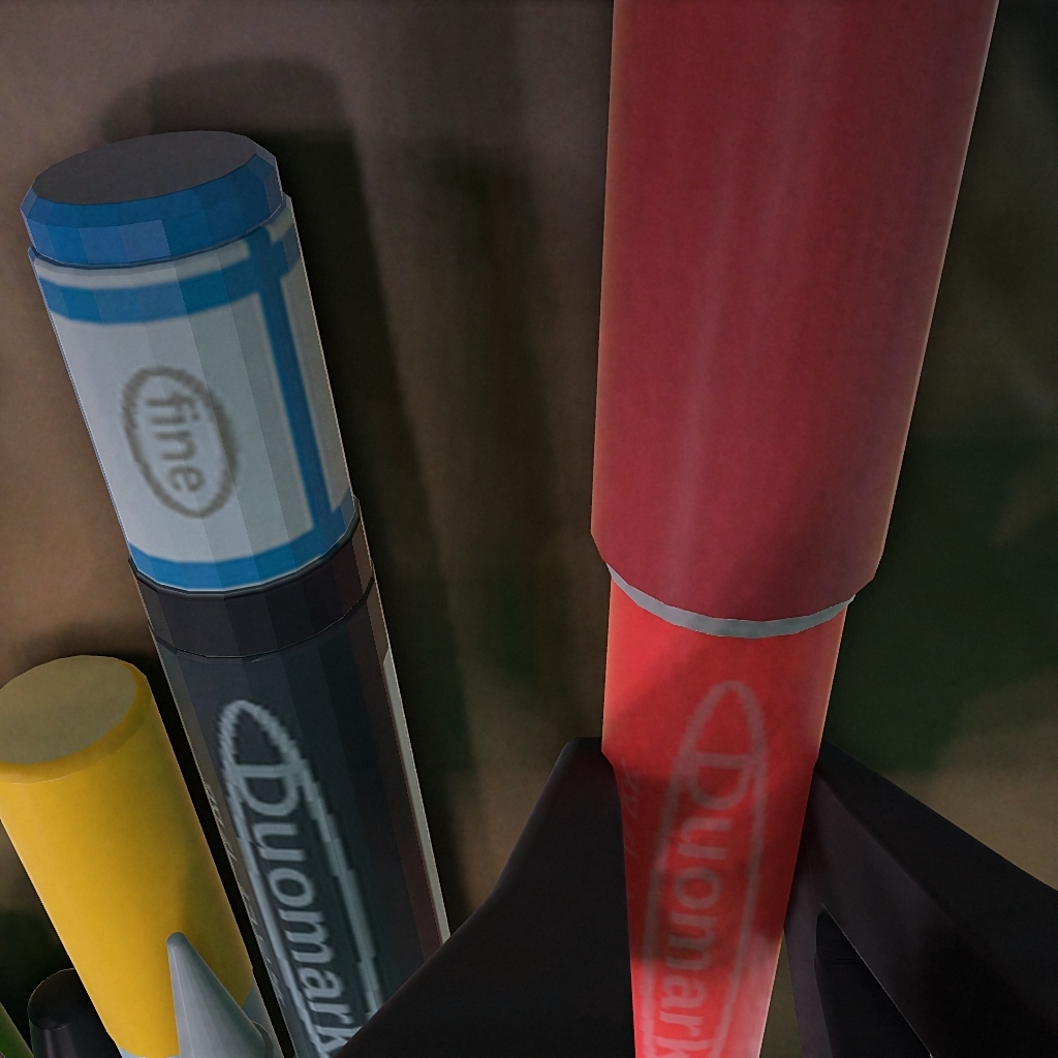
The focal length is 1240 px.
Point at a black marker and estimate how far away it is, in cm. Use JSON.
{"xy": [199, 267], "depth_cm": 7.0}
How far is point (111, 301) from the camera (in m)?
0.070
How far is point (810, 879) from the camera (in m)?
0.095
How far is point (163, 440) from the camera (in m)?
0.075
